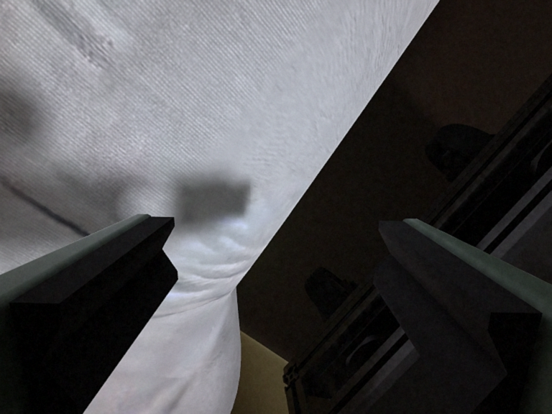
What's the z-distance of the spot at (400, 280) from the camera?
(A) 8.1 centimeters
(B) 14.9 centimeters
(A) 8.1 centimeters
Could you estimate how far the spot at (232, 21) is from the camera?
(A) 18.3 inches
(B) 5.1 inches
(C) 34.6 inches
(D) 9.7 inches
(B) 5.1 inches
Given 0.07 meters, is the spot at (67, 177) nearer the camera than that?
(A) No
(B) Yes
(A) No
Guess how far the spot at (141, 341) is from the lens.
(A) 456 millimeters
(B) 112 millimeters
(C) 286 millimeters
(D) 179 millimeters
(D) 179 millimeters
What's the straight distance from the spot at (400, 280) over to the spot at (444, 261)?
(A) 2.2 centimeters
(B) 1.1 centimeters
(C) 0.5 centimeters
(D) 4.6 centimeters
(A) 2.2 centimeters
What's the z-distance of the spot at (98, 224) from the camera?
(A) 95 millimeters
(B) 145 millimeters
(B) 145 millimeters
